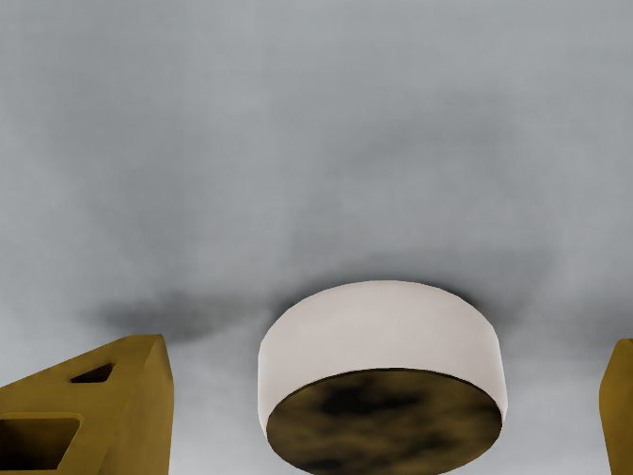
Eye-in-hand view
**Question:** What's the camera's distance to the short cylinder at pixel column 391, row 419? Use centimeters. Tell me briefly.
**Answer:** About 9.6 centimeters from the camera.

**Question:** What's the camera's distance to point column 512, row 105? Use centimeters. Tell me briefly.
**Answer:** About 7.5 centimeters from the camera.

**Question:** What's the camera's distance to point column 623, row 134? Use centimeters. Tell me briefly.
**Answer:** About 7.8 centimeters from the camera.

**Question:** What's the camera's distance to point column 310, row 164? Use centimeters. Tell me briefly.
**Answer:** About 8.1 centimeters from the camera.

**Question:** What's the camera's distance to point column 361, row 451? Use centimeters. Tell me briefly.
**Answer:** About 10.3 centimeters from the camera.

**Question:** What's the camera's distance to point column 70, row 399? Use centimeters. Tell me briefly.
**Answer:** About 8.0 centimeters from the camera.

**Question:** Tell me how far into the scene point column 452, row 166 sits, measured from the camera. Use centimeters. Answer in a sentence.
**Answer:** Point column 452, row 166 sits about 8.1 centimeters away.

